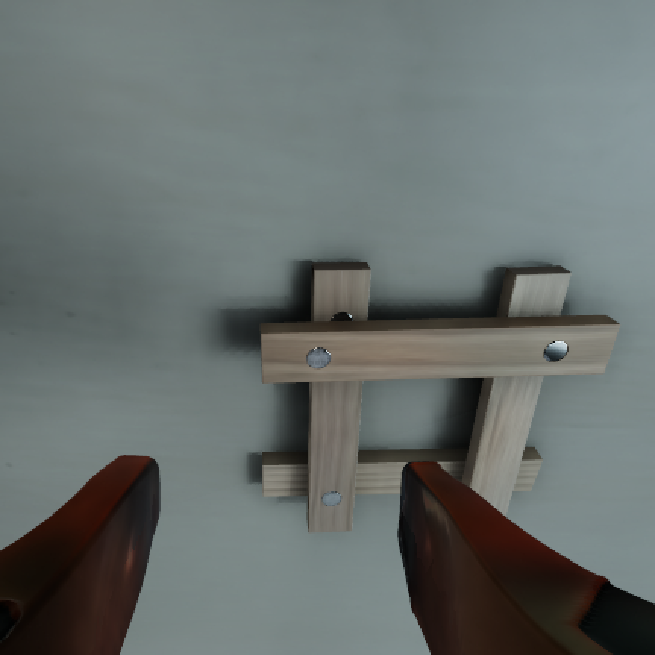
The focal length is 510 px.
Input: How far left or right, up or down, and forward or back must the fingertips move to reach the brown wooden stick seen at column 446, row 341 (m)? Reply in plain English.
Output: 0.053 meters right, 0.023 meters up and 0.052 meters forward, relative to the hand.
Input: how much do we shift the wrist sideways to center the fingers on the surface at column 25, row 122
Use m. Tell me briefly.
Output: That's 0.065 meters left.
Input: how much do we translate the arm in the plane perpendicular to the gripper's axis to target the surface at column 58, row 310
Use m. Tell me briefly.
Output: Approximately 0.069 meters left and 0.030 meters up.
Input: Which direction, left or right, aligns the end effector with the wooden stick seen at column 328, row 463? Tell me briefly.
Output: Right for the wooden stick seen at column 328, row 463.
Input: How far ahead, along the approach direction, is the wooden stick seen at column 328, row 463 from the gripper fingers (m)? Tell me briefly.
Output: Around 0.068 meters to go.
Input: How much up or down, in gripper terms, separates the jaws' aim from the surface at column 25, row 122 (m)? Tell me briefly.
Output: The surface at column 25, row 122 is 0.085 meters up.
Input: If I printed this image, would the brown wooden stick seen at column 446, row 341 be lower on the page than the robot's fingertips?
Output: No.
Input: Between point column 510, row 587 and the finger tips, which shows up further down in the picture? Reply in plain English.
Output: In the picture, point column 510, row 587 appears further down.
